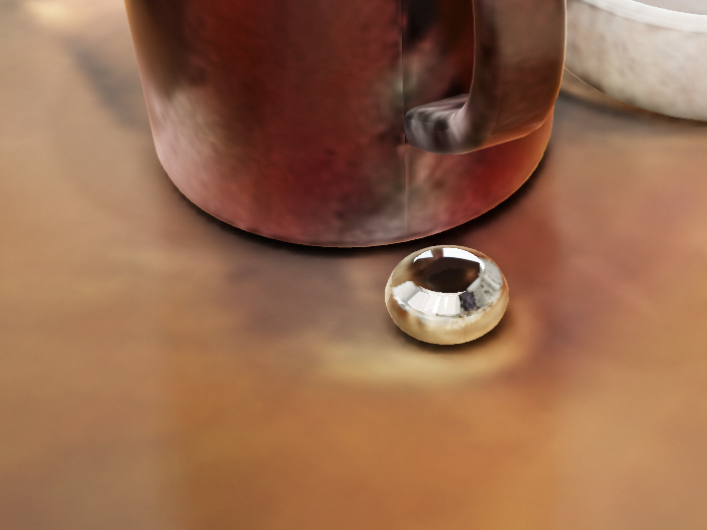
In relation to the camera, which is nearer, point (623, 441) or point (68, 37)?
point (623, 441)

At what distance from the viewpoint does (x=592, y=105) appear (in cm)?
36.8

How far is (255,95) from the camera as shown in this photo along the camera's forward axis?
12.56 inches

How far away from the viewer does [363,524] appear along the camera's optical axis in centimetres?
29.3

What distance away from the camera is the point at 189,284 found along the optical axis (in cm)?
33.5

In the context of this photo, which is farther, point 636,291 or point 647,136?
point 647,136

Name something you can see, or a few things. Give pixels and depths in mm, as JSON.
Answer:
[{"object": "small shiny bead", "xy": [441, 300], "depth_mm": 315}]

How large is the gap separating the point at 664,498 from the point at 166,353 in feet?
0.256

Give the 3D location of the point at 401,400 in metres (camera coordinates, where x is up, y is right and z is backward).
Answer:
(-0.020, 0.007, -0.312)

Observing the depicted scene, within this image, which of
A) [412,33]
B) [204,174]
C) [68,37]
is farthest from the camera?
[68,37]

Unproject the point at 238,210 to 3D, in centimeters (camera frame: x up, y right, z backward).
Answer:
(0.8, -1.8, -33.8)

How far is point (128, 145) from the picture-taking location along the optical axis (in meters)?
0.364

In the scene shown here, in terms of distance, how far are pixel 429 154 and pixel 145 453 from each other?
2.49 inches

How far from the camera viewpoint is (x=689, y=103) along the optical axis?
0.359 meters

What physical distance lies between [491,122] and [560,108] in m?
0.082

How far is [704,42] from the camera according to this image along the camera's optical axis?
0.348 metres

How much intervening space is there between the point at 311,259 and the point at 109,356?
0.121ft

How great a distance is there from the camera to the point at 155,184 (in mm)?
355
